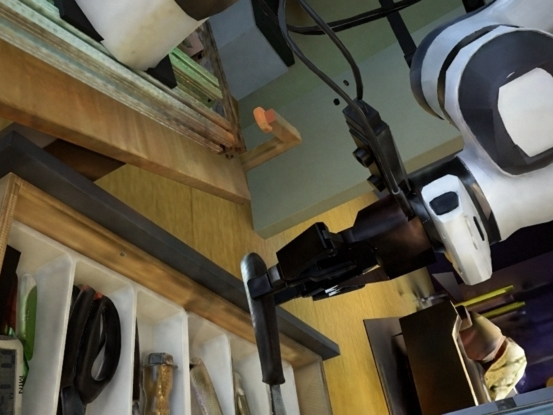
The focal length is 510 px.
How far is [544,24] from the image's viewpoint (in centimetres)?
48.9

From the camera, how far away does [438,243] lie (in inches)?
18.25

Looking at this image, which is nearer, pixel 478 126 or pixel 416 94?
pixel 478 126

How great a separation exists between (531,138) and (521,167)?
0.083 feet

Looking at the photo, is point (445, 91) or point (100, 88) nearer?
point (445, 91)

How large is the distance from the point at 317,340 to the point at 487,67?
565 millimetres

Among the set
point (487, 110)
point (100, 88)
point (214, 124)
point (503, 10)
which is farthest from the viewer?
point (214, 124)

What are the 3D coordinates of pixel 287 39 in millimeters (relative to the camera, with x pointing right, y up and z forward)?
(8, 124, 381)

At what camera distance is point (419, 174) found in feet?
1.566

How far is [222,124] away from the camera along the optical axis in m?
0.722

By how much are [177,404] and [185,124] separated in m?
0.349

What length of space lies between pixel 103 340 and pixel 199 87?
36.0 centimetres

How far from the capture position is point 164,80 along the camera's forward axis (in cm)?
59.8

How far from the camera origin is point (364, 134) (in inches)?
18.18

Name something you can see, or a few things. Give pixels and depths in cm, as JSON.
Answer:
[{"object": "scissors", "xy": [80, 383], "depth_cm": 50.2}, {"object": "knife", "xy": [260, 316], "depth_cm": 49.6}, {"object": "green utensil", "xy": [26, 329], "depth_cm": 48.9}]

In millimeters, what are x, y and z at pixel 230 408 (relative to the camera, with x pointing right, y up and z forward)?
(-61, -265, 678)

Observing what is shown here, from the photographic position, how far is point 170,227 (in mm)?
2210

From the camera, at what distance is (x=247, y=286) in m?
0.506
